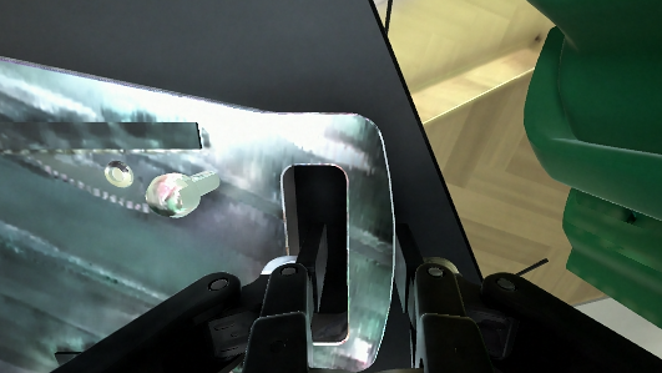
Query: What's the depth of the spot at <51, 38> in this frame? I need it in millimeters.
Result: 118mm.
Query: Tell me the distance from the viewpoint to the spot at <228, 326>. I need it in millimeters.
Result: 72mm.
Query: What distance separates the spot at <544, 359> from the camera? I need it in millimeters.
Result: 61mm.
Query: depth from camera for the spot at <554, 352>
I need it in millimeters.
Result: 59mm.
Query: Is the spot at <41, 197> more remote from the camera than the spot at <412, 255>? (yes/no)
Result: Yes.
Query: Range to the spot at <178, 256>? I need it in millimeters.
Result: 116mm.
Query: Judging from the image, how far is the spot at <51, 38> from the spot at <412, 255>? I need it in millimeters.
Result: 169mm.
